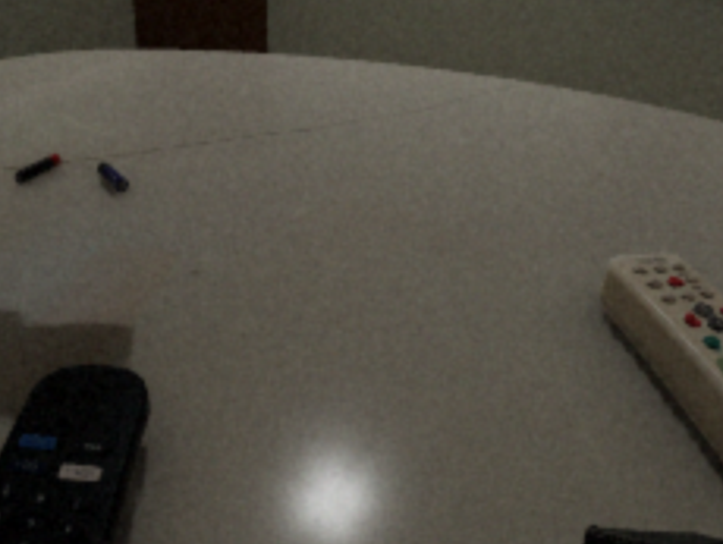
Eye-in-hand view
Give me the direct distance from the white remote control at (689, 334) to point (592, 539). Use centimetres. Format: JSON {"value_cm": 15.1}
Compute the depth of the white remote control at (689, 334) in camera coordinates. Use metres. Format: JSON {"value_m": 0.199}
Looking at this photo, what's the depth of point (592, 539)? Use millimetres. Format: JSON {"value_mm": 81}
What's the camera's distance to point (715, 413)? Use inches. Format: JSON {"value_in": 6.9}
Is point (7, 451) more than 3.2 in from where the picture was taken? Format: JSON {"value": true}
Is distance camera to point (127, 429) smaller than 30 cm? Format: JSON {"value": true}
